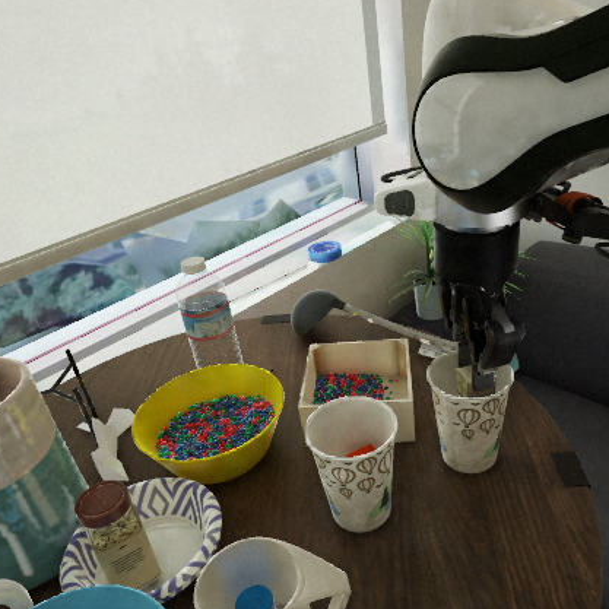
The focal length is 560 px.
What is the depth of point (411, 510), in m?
0.583
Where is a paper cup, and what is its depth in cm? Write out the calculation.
Location: (365, 421)
Opposite edges: (350, 396), (350, 531)
Apparent size = 531 - 396 = 135 px
Physical size ≈ 13.3 cm
Depth = focal length × physical size / apparent size = 560 × 13.3 / 135 = 55.2 cm
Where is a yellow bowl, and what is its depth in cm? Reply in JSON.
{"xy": [203, 433], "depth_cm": 69.0}
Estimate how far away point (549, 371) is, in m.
1.693
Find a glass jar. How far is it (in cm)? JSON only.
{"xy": [121, 545], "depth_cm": 49.5}
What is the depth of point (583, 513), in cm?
55.8
